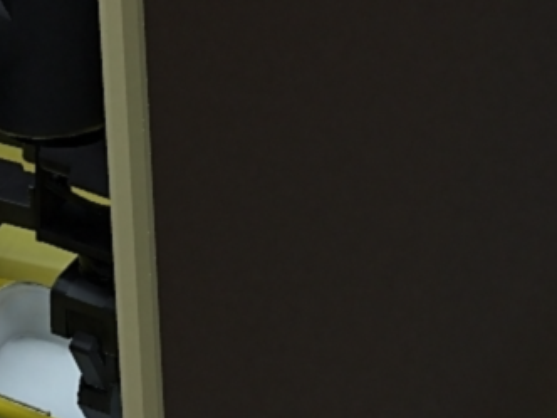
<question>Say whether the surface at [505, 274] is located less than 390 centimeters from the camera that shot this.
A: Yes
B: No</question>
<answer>A</answer>
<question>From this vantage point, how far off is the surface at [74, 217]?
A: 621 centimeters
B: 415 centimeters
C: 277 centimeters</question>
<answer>C</answer>
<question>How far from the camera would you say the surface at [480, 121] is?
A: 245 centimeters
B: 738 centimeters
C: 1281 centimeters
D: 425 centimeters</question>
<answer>A</answer>
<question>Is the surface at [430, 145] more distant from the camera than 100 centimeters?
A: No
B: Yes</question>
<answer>B</answer>
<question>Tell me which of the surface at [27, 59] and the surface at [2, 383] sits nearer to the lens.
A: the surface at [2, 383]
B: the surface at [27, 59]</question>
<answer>B</answer>
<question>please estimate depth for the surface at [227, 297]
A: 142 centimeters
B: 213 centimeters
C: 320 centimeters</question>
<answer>B</answer>
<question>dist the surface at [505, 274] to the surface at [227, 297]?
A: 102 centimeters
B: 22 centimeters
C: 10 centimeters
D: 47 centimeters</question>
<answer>D</answer>
